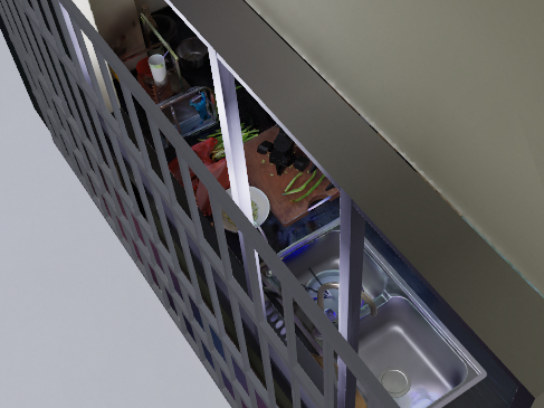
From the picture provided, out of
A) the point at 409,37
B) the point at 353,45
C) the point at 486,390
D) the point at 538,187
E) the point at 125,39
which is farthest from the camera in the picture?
the point at 125,39

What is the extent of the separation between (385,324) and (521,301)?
176.9 centimetres

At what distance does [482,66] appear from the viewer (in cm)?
99.2

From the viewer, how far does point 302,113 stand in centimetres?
134.9

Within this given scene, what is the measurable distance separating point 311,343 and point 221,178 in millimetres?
694

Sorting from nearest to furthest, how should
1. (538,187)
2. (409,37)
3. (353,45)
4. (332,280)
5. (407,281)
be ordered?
(538,187)
(409,37)
(353,45)
(407,281)
(332,280)

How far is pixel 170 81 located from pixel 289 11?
2.05 m

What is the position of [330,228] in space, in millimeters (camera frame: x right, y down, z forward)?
(206, 87, 2919)

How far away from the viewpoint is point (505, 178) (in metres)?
1.06

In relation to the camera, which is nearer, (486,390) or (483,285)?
(483,285)

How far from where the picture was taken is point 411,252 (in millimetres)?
1177

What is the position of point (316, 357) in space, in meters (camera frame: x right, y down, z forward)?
(0.139, 0.475, 2.547)

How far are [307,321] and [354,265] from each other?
131.9cm

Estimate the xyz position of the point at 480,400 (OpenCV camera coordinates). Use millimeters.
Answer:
(636, 599, 2498)

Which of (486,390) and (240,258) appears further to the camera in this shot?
(240,258)

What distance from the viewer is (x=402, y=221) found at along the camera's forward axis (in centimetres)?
120.9

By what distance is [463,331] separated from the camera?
8.662 ft

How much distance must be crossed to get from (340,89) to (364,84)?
9.0 cm

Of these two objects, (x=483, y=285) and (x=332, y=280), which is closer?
(x=483, y=285)

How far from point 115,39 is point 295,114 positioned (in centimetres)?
205.5

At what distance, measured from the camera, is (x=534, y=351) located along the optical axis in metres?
1.07

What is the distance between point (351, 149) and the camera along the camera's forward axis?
1.30m

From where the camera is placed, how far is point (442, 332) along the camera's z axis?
2.65m
